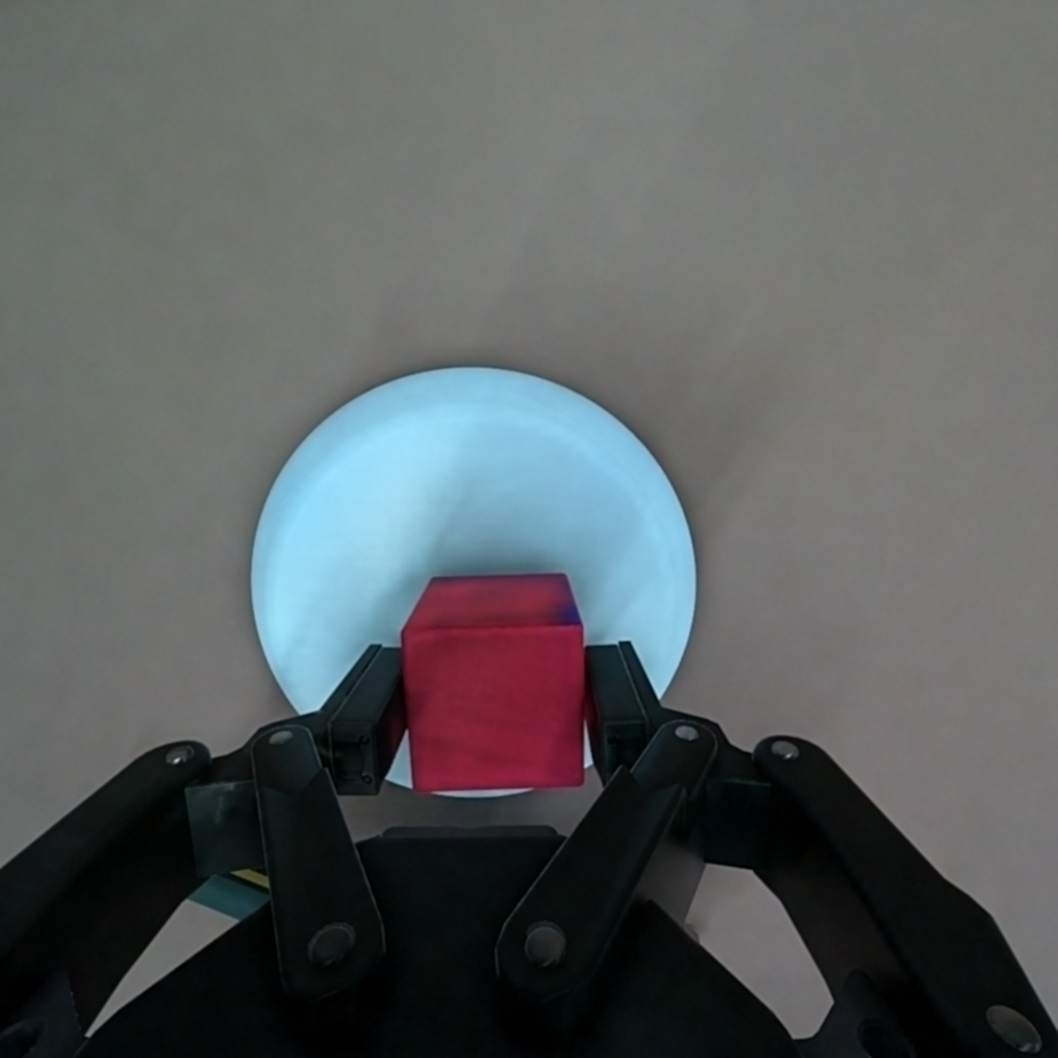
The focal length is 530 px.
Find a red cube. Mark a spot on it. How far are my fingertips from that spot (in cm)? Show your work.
Where the fingertips would meet: at (502, 664), depth ≈ 17.6 cm
Red cube: at (481, 712), depth ≈ 14.4 cm
Ahead = object depth − fingertip depth = 14.4 − 17.6 = -3.2 cm
Right of the fingertips ≈ -0.4 cm
Down from the fingertips ≈ 0.5 cm
Straight-line distance = √(ahead² + right² + down²) = √((-3.2)² + (-0.4)² + 0.5²) = 3.3 cm
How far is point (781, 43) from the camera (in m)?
0.185
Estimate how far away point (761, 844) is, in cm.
10.2
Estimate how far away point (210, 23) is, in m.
0.181
